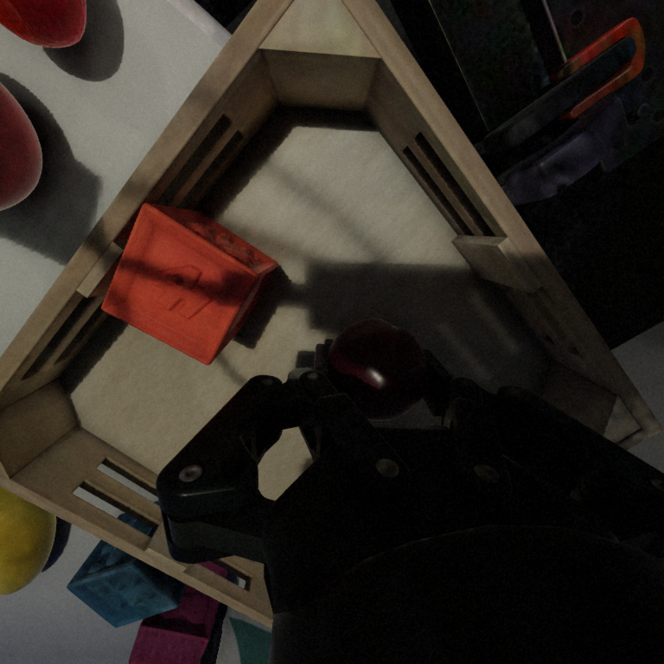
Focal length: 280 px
> Now determine: the orange toy block at pixel [173, 264] or pixel [512, 111], which is farther from the camera? Reply in plain English.
Pixel [512, 111] is farther.
> Tell me how far into the scene pixel [539, 485] sits, measured from the camera. Reply in plain English.
Depth: 7.5 centimeters.
> What depth does the camera see pixel [468, 457] at? Reply in plain English.
Estimated at 7.5 centimeters.
